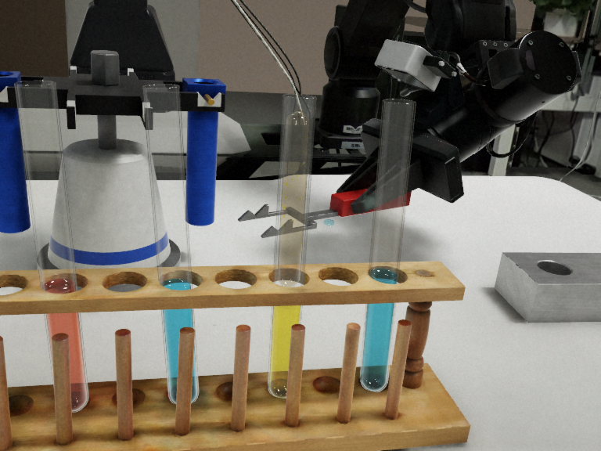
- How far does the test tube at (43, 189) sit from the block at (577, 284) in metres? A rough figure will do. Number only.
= 0.40
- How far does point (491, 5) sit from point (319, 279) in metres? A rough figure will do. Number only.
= 0.37
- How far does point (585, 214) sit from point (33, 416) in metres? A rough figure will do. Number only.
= 0.67
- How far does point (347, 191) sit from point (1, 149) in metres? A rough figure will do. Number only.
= 0.27
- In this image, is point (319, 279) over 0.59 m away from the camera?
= No
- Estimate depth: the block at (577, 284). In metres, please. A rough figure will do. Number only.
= 0.48
